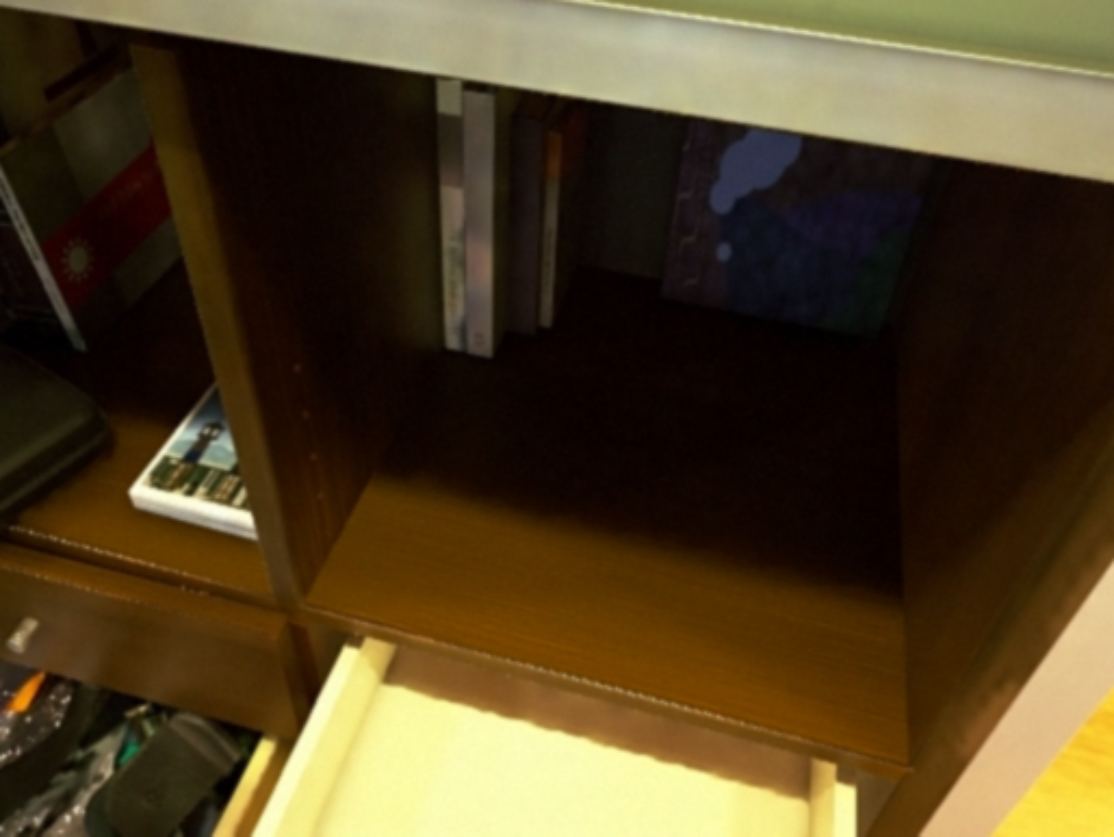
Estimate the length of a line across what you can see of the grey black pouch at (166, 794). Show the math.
Actual size ~ 5.5 cm
Edge pixels: (129, 756), (187, 815)
Apparent size = sqrt((187 - 129)**2 + (815 - 756)**2) = 83 px
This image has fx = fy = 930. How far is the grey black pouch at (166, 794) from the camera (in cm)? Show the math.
Distance = focal length * actual size / apparent size = 930 * 5.5 / 83 = 61.6 cm
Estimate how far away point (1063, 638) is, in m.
0.902
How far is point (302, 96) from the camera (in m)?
0.405
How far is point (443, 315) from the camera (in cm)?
67.9
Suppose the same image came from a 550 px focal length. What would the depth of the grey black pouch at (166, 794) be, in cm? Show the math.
Distance = focal length * actual size / apparent size = 550 * 5.5 / 83 = 36.4 cm
